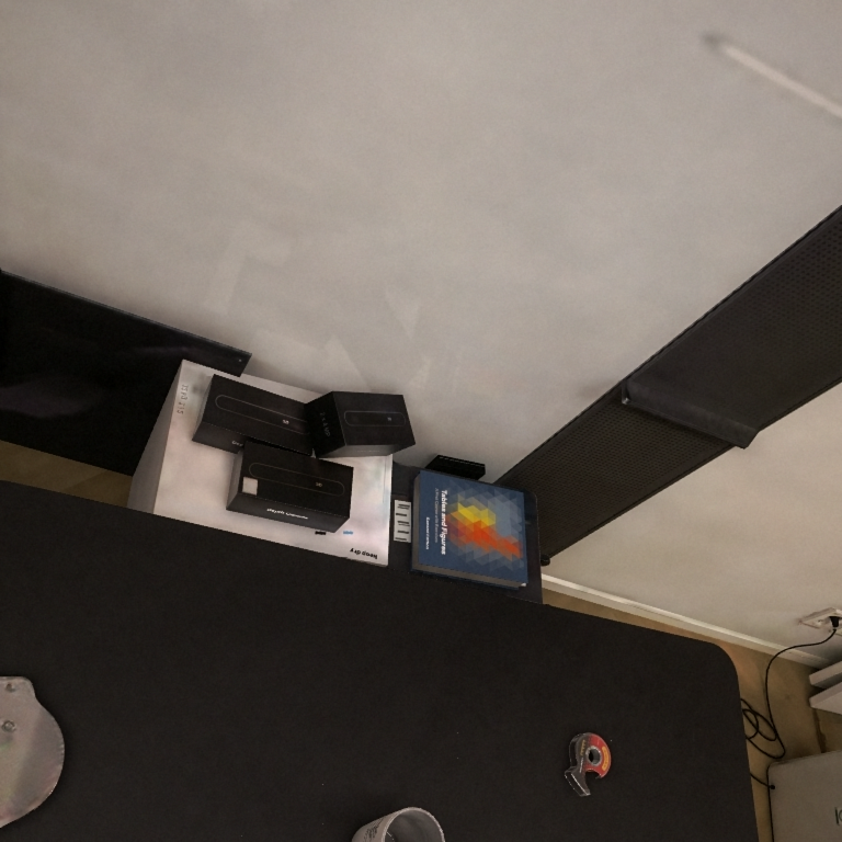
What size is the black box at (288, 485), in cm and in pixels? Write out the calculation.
Physical size ≈ 21.0 cm
Edge pixels: (231, 474), (350, 499)
Size in pixels = √((350 - 231)² + (499 - 474)²) = 122 px
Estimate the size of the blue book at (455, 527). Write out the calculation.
Physical size ≈ 24.2 cm
Edge pixels: (411, 519), (526, 540)
Size in pixels = √((526 - 411)² + (540 - 519)²) = 117 px
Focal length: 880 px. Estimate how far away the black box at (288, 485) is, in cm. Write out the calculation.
Distance from the camera = focal length × physical size / size in pixels = 880 × 21.0 / 122 = 151.5 cm
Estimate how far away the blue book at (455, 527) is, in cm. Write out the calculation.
Distance from the camera = focal length × physical size / size in pixels = 880 × 24.2 / 117 = 182.0 cm
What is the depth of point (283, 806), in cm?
113.7
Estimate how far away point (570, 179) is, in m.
1.209
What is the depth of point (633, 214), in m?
1.252
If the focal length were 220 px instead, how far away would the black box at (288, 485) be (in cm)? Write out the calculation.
Distance from the camera = focal length × physical size / size in pixels = 220 × 21.0 / 122 = 37.9 cm
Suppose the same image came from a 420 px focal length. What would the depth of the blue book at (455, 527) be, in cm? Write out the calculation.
Distance from the camera = focal length × physical size / size in pixels = 420 × 24.2 / 117 = 86.9 cm
